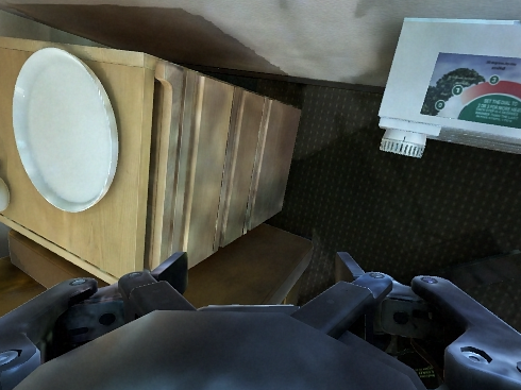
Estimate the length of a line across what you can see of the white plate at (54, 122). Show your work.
Real size ≈ 26.5 cm
Edge pixels: (49, 47), (81, 211)
Apparent size = √((81 - 49)² + (211 - 47)²) = 167 px
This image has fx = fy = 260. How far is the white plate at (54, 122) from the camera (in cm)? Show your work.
Distance from the camera = focal length · real size / apparent size = 260 · 26.5 / 167 = 41.3 cm
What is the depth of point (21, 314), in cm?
7.8
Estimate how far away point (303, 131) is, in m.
1.019
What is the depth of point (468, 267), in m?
0.814
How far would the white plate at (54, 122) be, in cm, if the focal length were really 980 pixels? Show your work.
Distance from the camera = focal length · real size / apparent size = 980 · 26.5 / 167 = 155.5 cm
